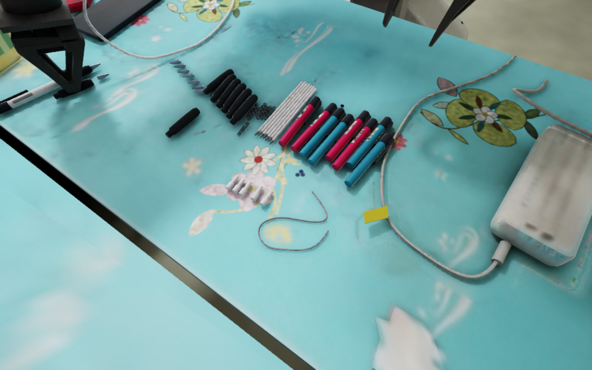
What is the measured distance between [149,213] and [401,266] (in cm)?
26.0

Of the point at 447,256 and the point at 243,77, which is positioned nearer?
the point at 447,256

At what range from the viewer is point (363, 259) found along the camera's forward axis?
0.311m

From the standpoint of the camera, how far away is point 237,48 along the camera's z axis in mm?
485

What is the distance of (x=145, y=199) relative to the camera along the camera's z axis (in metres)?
0.355

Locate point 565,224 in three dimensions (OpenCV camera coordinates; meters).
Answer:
(0.239, 0.035, 0.292)

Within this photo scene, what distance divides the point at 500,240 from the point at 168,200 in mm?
338

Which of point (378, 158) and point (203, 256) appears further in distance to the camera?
point (378, 158)

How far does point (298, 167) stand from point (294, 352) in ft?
0.610

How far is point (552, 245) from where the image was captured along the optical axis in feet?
0.930

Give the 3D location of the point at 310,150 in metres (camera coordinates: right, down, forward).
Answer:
(0.017, -0.040, 0.372)

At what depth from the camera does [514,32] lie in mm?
1591

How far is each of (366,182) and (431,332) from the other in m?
0.154

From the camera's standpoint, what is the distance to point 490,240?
31.7cm

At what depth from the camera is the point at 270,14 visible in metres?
0.528

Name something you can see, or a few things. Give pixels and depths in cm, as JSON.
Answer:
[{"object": "white power bank", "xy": [537, 196], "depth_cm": 30.8}, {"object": "charging cable", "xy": [500, 251], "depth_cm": 30.1}, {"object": "blue pen barrel", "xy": [388, 122], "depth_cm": 38.6}]

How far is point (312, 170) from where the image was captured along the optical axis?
36.7cm

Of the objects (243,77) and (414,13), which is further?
(414,13)
